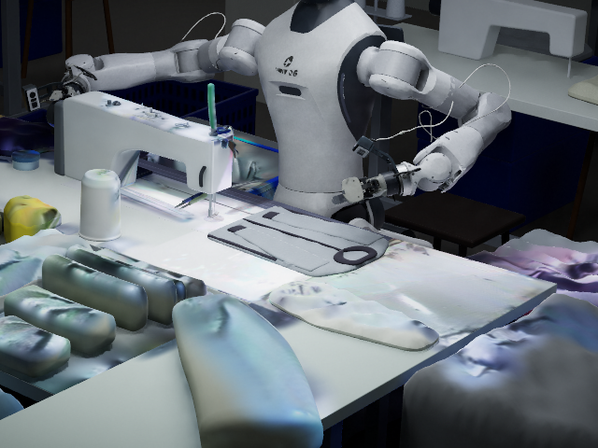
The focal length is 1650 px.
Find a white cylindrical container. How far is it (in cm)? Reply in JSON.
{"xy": [92, 194], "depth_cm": 385.6}
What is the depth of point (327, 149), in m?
4.150
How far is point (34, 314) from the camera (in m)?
3.487
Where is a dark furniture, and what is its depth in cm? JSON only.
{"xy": [436, 207], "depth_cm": 499.8}
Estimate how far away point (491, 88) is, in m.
5.214
